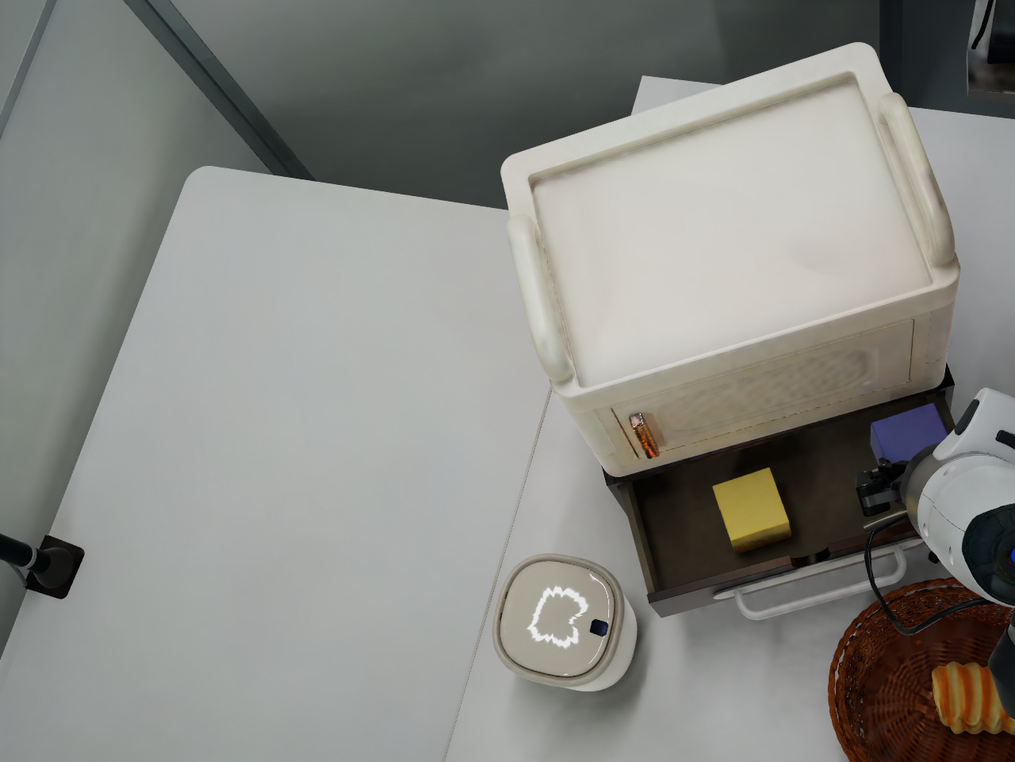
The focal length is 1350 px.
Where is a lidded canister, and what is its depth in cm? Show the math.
Pixel: (591, 647)
Opposite edges: (553, 685), (579, 557)
Size in the image = sqrt((579 - 553)^2 + (685 - 557)^2) = 131 px
Real size ≈ 13.4 cm
Distance = focal length * real size / size in the image = 1350 * 13.4 / 131 = 138.1 cm
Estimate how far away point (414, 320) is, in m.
1.710
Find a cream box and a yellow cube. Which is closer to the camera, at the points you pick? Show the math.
Cream box: at (695, 253), depth ≈ 117.1 cm
Yellow cube: at (745, 496), depth ≈ 133.6 cm
Comparison: 117.1 < 133.6
Closer to the camera: cream box
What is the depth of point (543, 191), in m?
1.230
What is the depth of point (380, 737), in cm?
153.8
